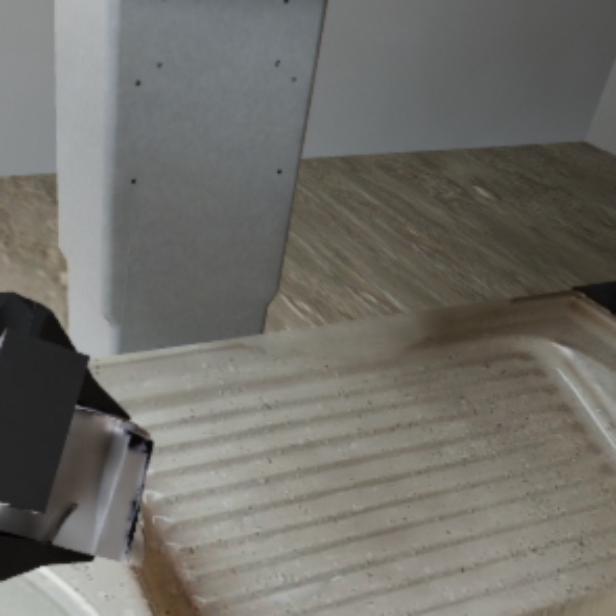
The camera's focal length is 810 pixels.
Checking: how far is pixel (103,393) from pixel (218,449) in m?
0.283

How far from pixel (581,364) is pixel (186,475) in m?
0.385

Checking: how far is pixel (581,364) from my camera right now in m?
0.761

From where the camera is, is pixel (218,449) the more distant one compared to pixel (103,393)?
yes

Give me the depth of pixel (299,427). Use m.
0.624

In terms of distance from the camera, by what margin does pixel (76,84) exceed pixel (186,475) in m?
0.140

depth from camera for pixel (333,443)
Use m.
0.623

